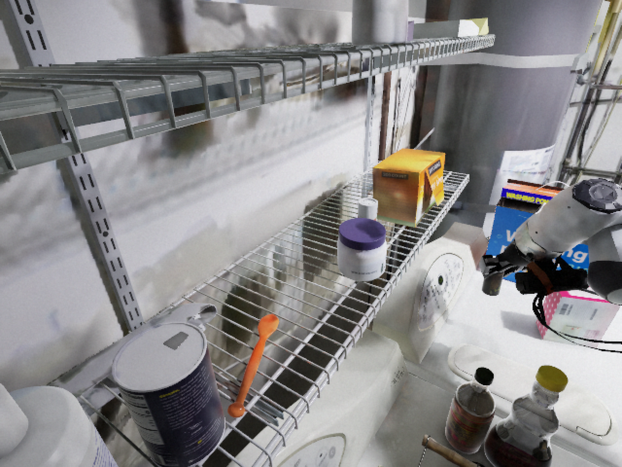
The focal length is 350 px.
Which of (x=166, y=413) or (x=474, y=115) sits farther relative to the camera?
(x=474, y=115)

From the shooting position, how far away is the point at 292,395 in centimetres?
117.2

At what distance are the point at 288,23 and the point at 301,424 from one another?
75.4cm

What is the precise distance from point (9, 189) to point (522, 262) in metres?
0.846

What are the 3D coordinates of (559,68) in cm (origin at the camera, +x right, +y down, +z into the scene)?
(81.1, -53.8, 114.0)

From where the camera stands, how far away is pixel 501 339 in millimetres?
916

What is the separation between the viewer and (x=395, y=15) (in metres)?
0.421

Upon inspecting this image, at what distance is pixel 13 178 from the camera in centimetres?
39.5

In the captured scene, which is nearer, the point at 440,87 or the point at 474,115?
the point at 474,115

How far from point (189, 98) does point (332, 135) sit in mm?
726

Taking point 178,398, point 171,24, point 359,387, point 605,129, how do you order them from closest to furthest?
1. point 178,398
2. point 171,24
3. point 359,387
4. point 605,129

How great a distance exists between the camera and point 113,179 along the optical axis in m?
0.490

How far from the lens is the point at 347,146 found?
1045 mm

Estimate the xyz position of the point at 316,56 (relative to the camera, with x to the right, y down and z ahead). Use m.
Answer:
(0.004, -0.146, 0.288)

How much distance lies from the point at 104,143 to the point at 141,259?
1.447ft

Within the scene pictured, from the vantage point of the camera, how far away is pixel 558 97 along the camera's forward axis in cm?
119.6

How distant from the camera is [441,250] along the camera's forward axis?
3.355 ft
